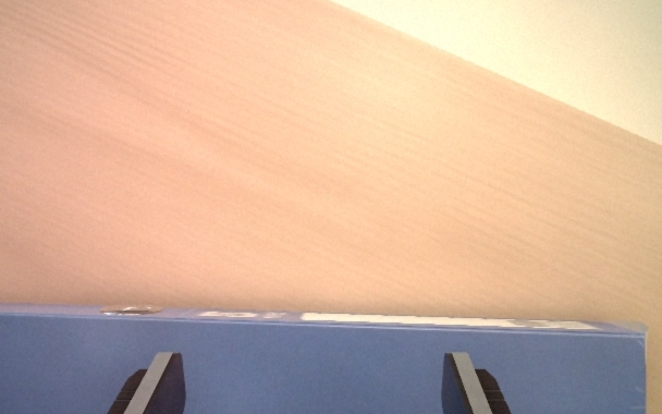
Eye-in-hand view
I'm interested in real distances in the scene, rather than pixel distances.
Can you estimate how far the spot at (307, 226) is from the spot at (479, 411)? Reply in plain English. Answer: Looks like 15.4 centimetres.
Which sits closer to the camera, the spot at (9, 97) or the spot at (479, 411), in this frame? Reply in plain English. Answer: That's the spot at (479, 411).
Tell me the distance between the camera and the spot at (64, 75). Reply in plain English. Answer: Estimated at 29.1 centimetres.
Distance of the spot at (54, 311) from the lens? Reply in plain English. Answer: It's about 25.5 centimetres away.
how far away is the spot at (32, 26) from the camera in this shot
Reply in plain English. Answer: 29.3 centimetres, roughly.
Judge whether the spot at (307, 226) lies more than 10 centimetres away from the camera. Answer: yep
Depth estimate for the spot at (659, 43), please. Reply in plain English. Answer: 44.0 centimetres from the camera.
